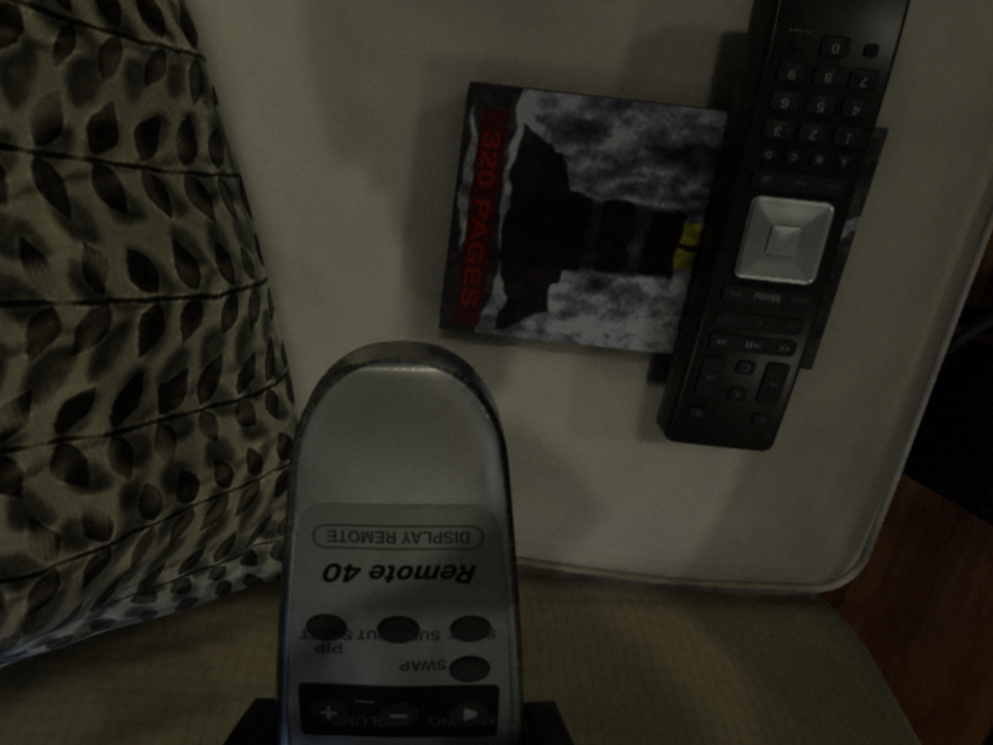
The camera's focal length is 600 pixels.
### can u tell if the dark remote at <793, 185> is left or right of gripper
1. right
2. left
1

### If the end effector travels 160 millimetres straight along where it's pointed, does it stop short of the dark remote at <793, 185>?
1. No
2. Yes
1

